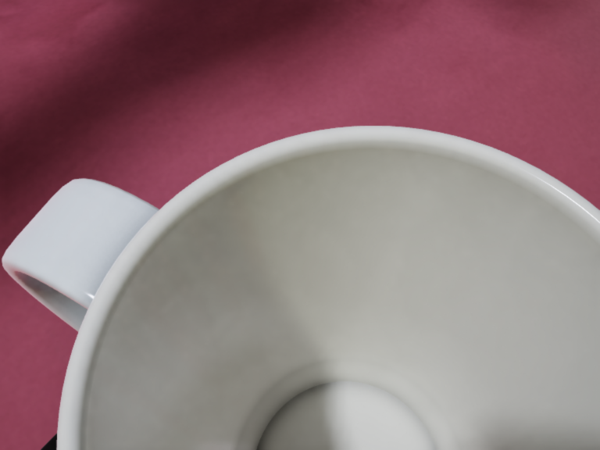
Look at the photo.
**Which is the more distant of the spot at (530, 408) and the spot at (550, 4)?**
the spot at (550, 4)

**what depth is the spot at (225, 99) at
(Unit: centimeters)**
23.5 centimeters

**What depth would a depth sensor at the camera report for the spot at (370, 12), in centimeters?**
26.1 centimeters

**How far are the spot at (550, 4) and the spot at (530, 408) from each other, in centimeters?**
21.3 centimeters

**Not the pixel distance, the real one: how far is the spot at (351, 409) from the spot at (91, 321), in centimeters?**
10.9 centimeters

**What's the as-the-crow-flies distance from the spot at (370, 12) to the spot at (225, 99), in centimeters?**
7.8 centimeters

**Pick the farther one: the spot at (124, 97) or the spot at (351, 409).**
the spot at (124, 97)

